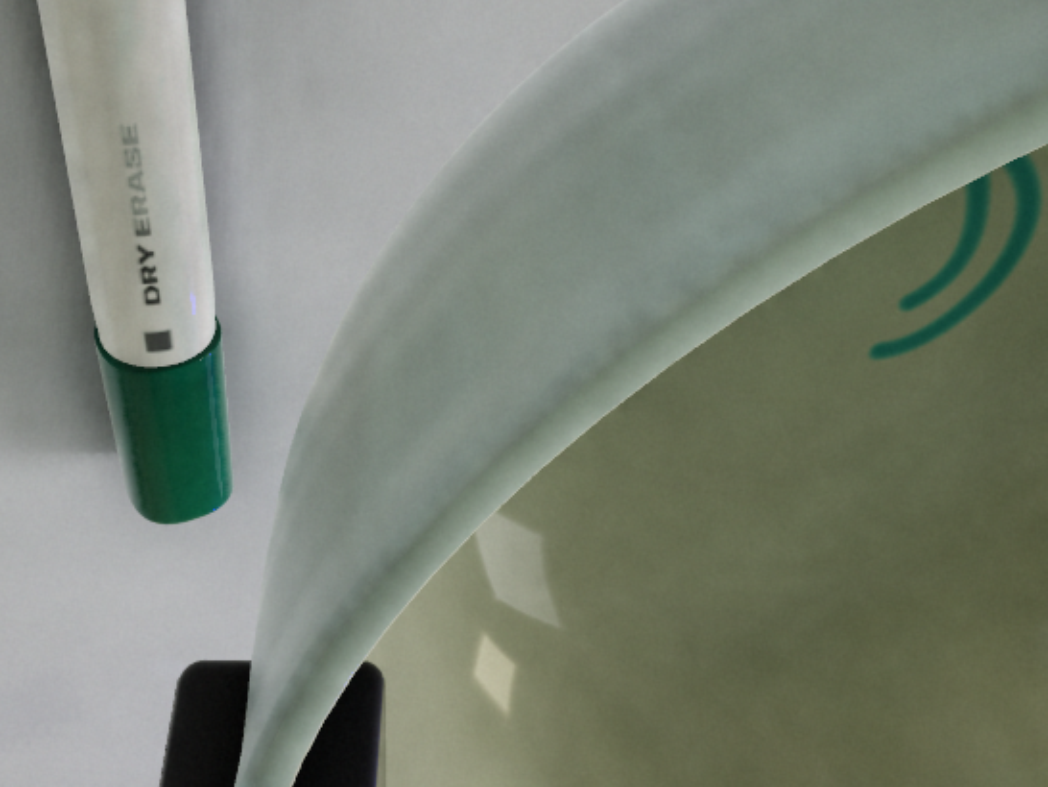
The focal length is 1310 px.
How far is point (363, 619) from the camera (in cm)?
7.7
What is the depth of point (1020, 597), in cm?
18.5
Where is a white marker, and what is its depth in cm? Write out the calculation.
Position in the image: (118, 154)
Opposite edges: (67, 173), (201, 159)
Apparent span = √((201 - 67)² + (173 - 159)²) = 135 px
True span ≈ 1.8 cm
Distance from the camera = focal length × true span / apparent span = 1310 × 1.8 / 135 = 17.5 cm
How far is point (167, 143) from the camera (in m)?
0.171
